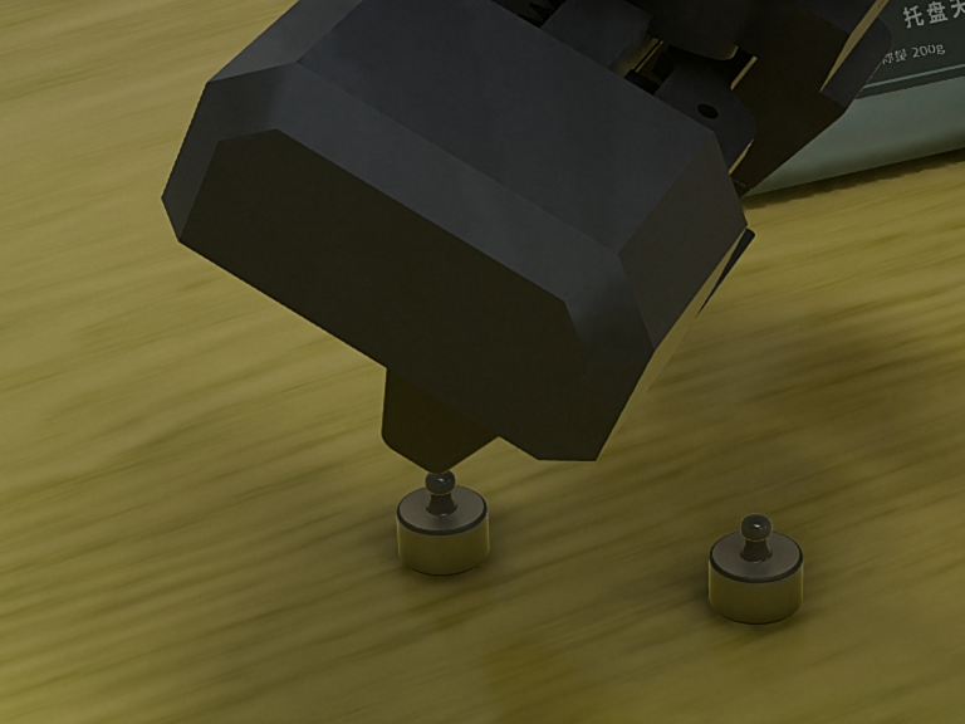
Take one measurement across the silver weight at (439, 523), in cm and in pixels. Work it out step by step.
Actual size ≈ 1.4 cm
Endpoints: (397, 527), (487, 520)
Size in pixels = sqrt((487 - 397)^2 + (527 - 520)^2) = 90 px
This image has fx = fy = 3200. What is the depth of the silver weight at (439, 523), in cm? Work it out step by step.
Depth = focal length * actual size / size in pixels = 3200 * 1.4 / 90 = 49.8 cm
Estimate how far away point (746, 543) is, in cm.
49.1
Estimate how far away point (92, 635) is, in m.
0.497
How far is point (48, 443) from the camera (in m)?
0.547
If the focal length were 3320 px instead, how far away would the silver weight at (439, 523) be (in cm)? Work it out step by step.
Depth = focal length * actual size / size in pixels = 3320 * 1.4 / 90 = 51.6 cm
